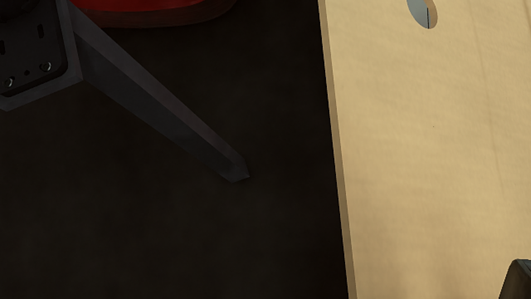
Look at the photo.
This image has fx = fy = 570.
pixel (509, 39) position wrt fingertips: right 0.089m, up 0.004m and forward 0.108m
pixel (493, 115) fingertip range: 0.109m
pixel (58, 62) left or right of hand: left
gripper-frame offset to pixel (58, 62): left 0.164m, down 0.124m and forward 0.399m
